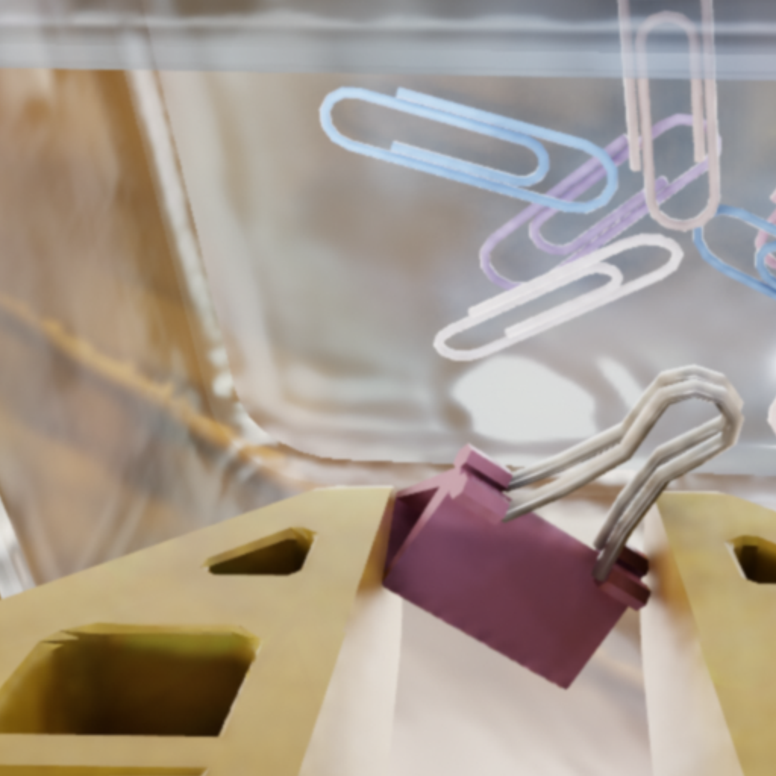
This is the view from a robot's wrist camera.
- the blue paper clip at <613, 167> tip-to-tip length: 28 mm.
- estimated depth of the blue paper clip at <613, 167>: 138 mm.
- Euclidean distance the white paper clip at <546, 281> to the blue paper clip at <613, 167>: 15 mm.
